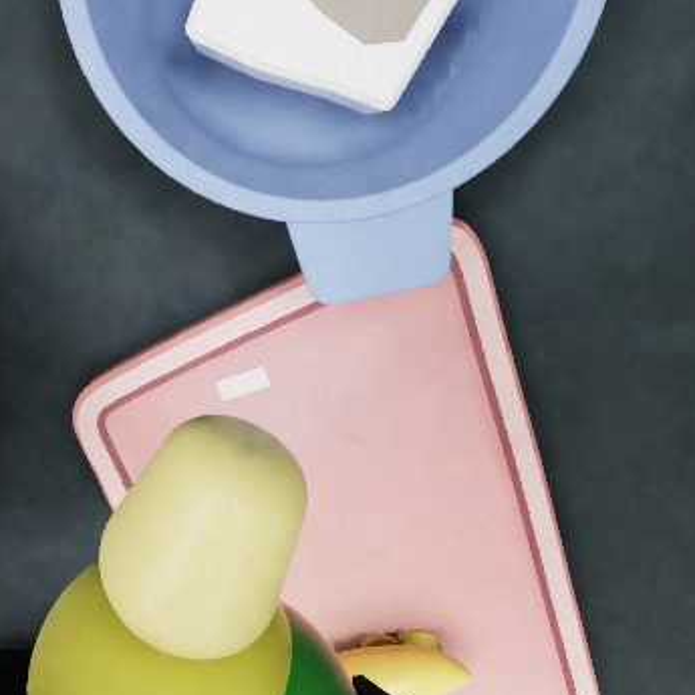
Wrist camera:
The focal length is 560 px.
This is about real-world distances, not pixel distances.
Checking: how far is the spot at column 272, row 127 from the spot at column 309, row 579? Tell me briefly.
=> Around 15.9 cm, point to point.
how much behind the spot at column 194, row 514 is the spot at column 655, row 329
Answer in a sentence.
=> It's 15.7 cm farther away.
What's the depth to the spot at column 198, row 208? Answer in a sentence.
=> That's 17.0 cm.
Quick one: depth of the spot at column 486, row 230? Answer in a sentence.
=> I'd say 18.9 cm.
Tell me the distance from the camera to the spot at column 395, row 550. Tell me briefly.
=> About 21.7 cm from the camera.
the spot at column 309, row 579 or the spot at column 272, row 127 nearer to camera
Answer in a sentence.
=> The nearer one is the spot at column 272, row 127.
Find the real distance, not the image one, between the spot at column 194, row 514 and the spot at column 395, row 550. Tell me briefly.
=> Approximately 17.4 cm.
